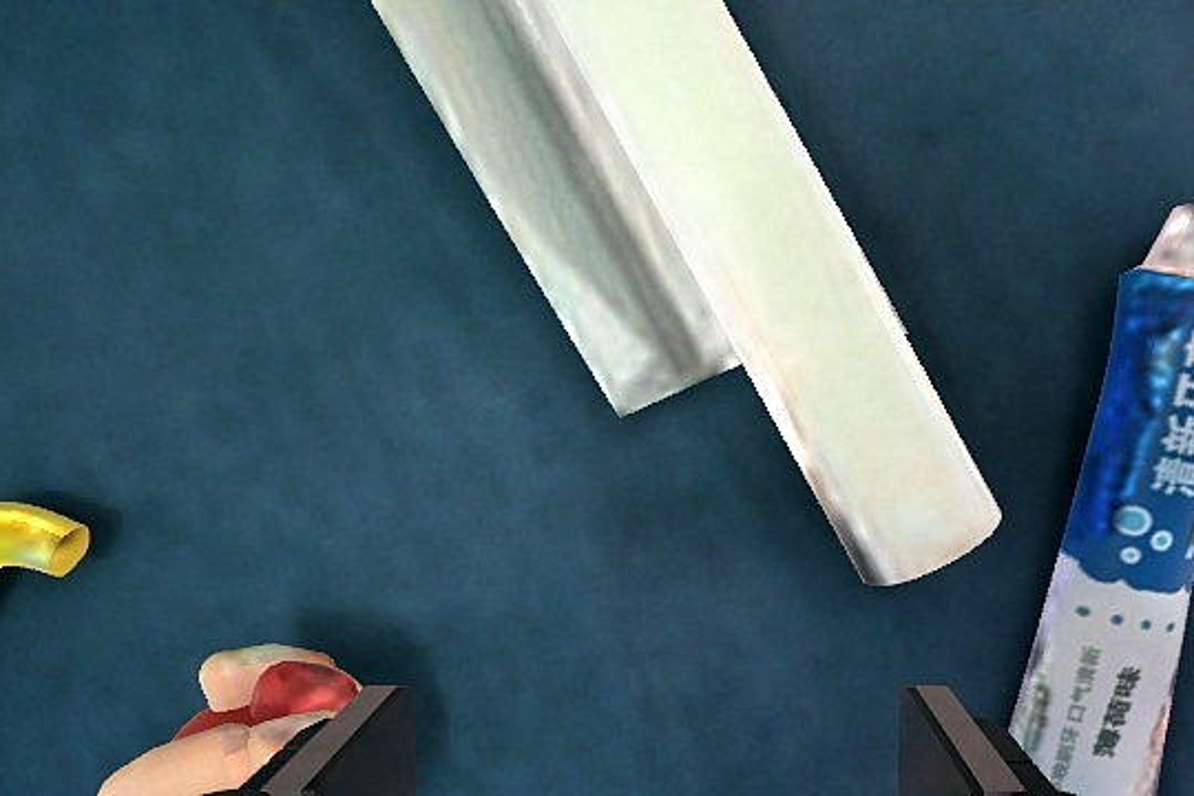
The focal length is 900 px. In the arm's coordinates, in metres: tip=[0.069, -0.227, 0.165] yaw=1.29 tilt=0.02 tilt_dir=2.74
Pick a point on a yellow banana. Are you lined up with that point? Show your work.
Yellow banana: at (9, 538)
Going straight down, the gripper lands at: (675, 568)
Gap right in the picture ≈ -0.183 m
Gap up in the picture ≈ 0.013 m
Picture right, in the arm's axes = (cos(yaw), sin(yaw)) = (cos(1.29), sin(1.29)) = (0.277, 0.961)
Picture up, in the arm's axes = (-sin(yaw), cos(yaw)) = (-0.961, 0.277)
Move = gap right × picture right + gap up × picture up = -0.183 × (0.277, 0.961) + 0.013 × (-0.961, 0.277) = (-0.063, -0.172) m
New position = tip + move = (0.069, -0.227) + (-0.063, -0.172) = (0.006, -0.399) m
Distance to move = √((-0.063)² + (-0.172)²) = 0.183 m
Lined up (within 0.02 m)? 0.183 ≥ 0.02, so no
